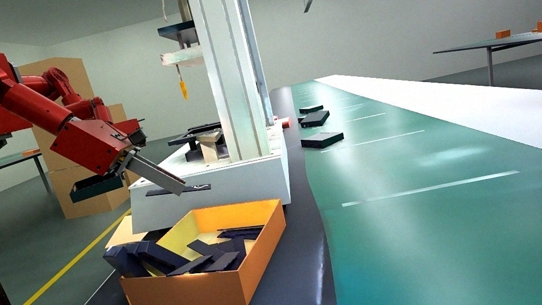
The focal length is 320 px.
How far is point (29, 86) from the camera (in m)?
1.075
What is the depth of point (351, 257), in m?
0.461
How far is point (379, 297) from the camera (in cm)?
37.4
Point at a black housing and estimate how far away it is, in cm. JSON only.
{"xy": [88, 188], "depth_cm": 71.0}
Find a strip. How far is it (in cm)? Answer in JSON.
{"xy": [220, 263], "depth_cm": 43.1}
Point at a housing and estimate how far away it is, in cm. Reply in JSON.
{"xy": [320, 117], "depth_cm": 148.1}
